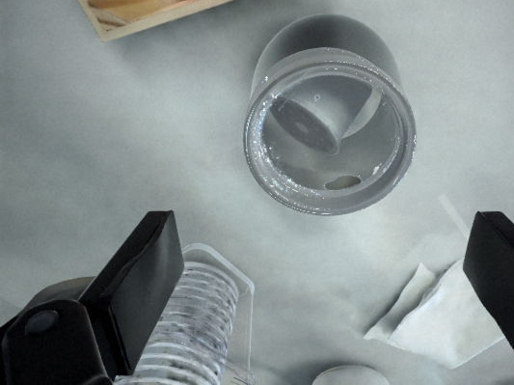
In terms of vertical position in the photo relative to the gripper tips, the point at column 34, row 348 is further down.
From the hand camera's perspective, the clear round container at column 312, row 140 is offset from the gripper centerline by 0.7 cm up.
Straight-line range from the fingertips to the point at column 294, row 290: 29.6 cm.
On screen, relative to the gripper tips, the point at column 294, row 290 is lower.
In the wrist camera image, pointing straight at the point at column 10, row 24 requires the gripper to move up.
